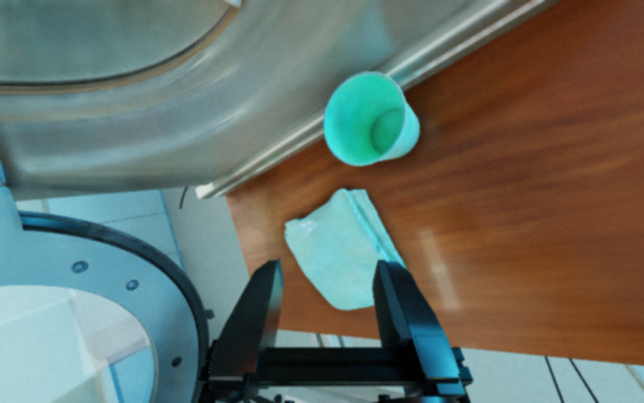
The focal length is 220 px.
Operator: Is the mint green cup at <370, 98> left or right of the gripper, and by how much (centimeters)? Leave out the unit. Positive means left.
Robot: -3.0
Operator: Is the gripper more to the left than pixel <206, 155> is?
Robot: no
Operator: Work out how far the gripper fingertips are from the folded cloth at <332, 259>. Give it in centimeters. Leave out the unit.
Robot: 10.0
